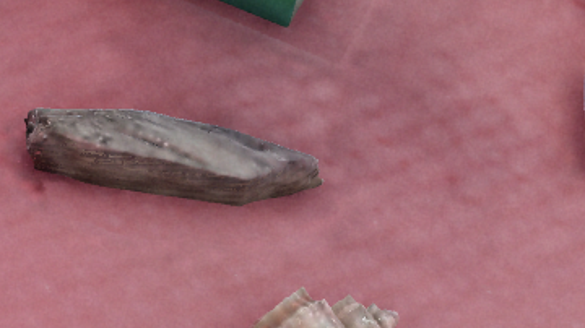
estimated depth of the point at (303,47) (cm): 103.0
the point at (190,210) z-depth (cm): 98.8
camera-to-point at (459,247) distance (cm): 99.5
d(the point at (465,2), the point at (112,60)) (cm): 9.6
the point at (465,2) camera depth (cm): 105.1
